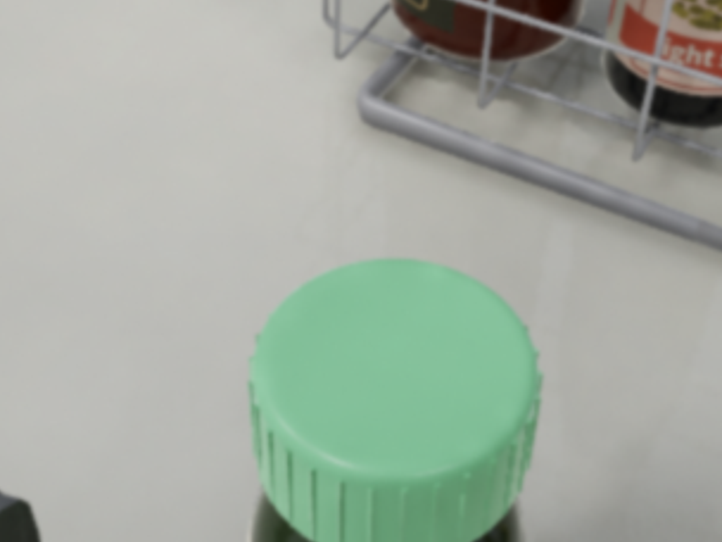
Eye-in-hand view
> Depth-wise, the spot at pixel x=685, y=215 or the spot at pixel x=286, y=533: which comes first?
the spot at pixel x=286, y=533
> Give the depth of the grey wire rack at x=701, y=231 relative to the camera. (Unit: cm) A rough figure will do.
35 centimetres
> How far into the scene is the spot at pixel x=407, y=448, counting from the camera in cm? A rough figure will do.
15 centimetres
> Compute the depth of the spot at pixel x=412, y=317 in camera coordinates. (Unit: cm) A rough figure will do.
17 centimetres
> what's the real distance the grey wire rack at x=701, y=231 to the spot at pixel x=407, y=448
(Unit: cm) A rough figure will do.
21 centimetres
